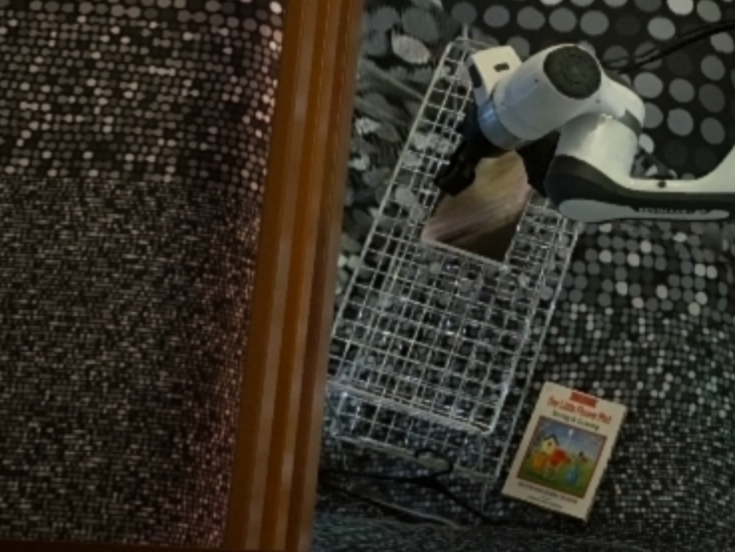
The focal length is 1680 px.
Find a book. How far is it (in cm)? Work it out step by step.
Location: (576, 467)
Edge pixels: (543, 509), (586, 394)
Size in pixels = sqrt((586 - 543)^2 + (509 - 394)^2) = 123 px
Real size ≈ 19.5 cm
Depth = focal length * real size / size in pixels = 1680 * 19.5 / 123 = 266.3 cm
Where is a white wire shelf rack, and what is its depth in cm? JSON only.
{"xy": [418, 411], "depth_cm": 218.2}
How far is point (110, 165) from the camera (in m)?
1.686
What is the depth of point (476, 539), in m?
2.383
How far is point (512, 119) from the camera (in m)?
2.069
